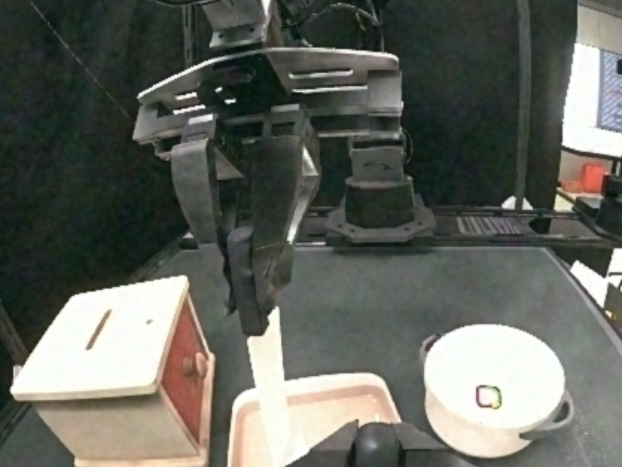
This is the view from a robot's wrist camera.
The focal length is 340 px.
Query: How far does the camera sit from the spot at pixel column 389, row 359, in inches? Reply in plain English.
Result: About 13.1 inches.
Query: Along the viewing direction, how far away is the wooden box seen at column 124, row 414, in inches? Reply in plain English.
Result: About 8.0 inches from the camera.
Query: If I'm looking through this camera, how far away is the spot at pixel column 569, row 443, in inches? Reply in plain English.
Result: It's roughly 7.2 inches from the lens.
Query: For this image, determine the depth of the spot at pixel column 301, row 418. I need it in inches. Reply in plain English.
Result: Depth: 10.7 inches.
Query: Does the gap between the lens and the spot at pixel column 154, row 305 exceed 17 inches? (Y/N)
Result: N
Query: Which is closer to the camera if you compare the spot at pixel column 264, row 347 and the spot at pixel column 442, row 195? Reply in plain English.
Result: The spot at pixel column 264, row 347 is closer.
